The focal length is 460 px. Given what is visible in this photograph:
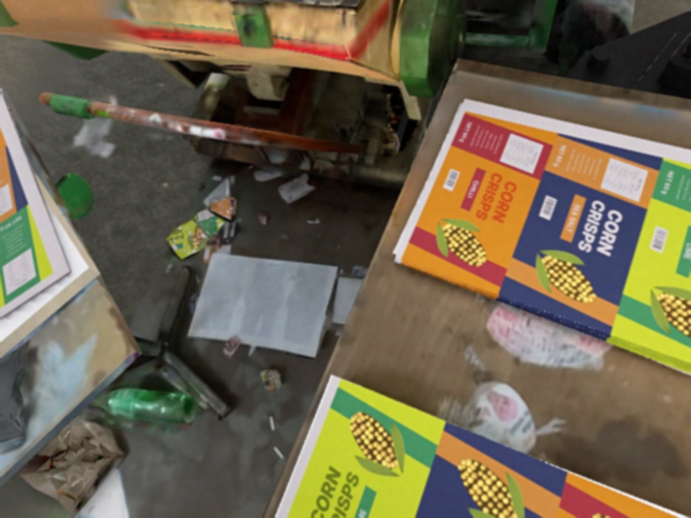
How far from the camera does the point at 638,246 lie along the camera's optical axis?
651 mm

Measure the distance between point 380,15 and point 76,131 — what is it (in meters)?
1.693

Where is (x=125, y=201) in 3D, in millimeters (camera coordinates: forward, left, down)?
(1798, 860, -226)

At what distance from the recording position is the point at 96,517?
139.5 centimetres

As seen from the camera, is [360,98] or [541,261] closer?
[541,261]

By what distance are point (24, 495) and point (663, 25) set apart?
7.772 feet

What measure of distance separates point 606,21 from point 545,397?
1.253 m

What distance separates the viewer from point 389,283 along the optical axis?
0.727 m

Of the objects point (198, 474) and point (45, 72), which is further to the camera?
point (45, 72)

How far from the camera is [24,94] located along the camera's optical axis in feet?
6.997

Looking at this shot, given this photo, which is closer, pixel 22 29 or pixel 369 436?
pixel 369 436

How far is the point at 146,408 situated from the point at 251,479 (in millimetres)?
385

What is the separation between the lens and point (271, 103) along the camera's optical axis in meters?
1.471

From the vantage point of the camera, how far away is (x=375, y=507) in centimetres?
58.6

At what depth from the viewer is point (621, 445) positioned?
1.939 ft

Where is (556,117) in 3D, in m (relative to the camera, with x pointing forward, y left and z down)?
(0.769, -0.353, -0.237)

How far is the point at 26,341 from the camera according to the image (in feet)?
2.354
